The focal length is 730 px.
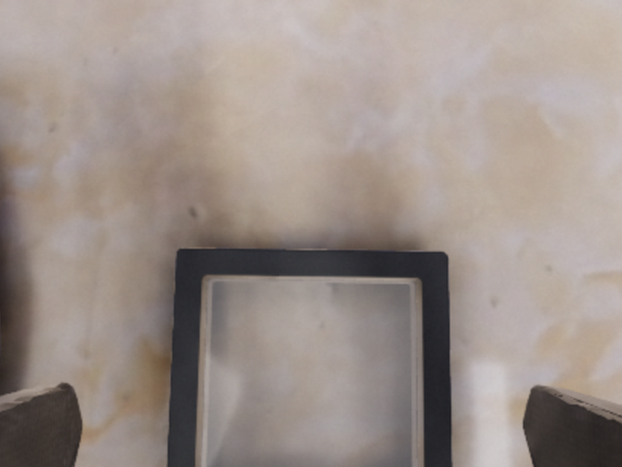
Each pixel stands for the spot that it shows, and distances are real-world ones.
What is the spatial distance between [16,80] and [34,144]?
0.82 inches

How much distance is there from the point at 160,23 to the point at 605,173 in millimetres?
139

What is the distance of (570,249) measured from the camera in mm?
208

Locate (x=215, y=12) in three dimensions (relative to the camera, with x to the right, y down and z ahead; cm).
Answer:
(-2.9, -6.7, 21.7)

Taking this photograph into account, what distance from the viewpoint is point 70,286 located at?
0.675 ft

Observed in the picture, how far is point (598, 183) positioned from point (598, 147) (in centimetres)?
1.1

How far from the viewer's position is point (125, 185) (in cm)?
21.0

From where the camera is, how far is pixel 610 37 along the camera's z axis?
217 millimetres

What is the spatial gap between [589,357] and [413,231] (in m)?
0.06

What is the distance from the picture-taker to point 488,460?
20.0 cm

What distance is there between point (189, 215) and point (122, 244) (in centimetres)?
2.1

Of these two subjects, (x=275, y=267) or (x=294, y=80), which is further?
(x=294, y=80)

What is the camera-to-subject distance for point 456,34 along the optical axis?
21.7 centimetres

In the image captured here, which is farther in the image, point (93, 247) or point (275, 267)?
point (93, 247)

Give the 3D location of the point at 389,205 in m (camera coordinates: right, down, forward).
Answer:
(0.023, -0.008, 0.209)

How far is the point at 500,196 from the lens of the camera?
0.21 meters

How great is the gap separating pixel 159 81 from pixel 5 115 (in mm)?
46

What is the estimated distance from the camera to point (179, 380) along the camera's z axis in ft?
0.59

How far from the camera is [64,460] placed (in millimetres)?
135

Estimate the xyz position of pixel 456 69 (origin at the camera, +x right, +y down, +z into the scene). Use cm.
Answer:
(4.3, -4.9, 21.5)

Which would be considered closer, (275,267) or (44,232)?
(275,267)
